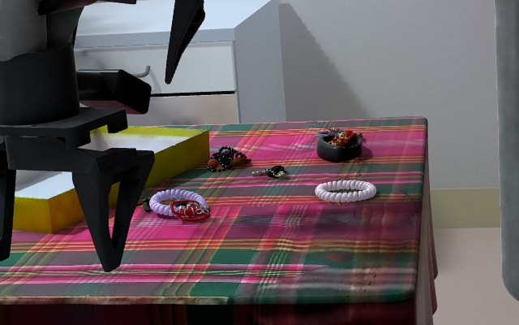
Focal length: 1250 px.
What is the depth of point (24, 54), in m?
0.779
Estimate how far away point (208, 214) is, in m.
1.156
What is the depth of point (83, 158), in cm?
76.7
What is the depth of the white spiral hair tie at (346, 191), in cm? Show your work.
Real span: about 5.9 cm
Edges: (314, 191), (376, 191)
Apparent span = 376 - 314 = 62 px
Depth = focal length * real span / apparent span = 1250 * 5.9 / 62 = 119.0 cm
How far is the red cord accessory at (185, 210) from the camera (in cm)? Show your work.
Real span: about 3.4 cm
Edges: (171, 210), (208, 210)
Apparent span = 208 - 171 = 37 px
Depth = focal length * real span / apparent span = 1250 * 3.4 / 37 = 114.9 cm
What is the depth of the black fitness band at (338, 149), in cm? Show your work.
Real span: about 5.1 cm
Edges: (316, 149), (362, 149)
Apparent span = 362 - 316 = 46 px
Depth = focal length * real span / apparent span = 1250 * 5.1 / 46 = 138.6 cm
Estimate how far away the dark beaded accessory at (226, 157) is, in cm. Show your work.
Real span: about 3.8 cm
Edges: (207, 162), (242, 154)
Apparent span = sqrt((242 - 207)^2 + (162 - 154)^2) = 36 px
Depth = focal length * real span / apparent span = 1250 * 3.8 / 36 = 131.9 cm
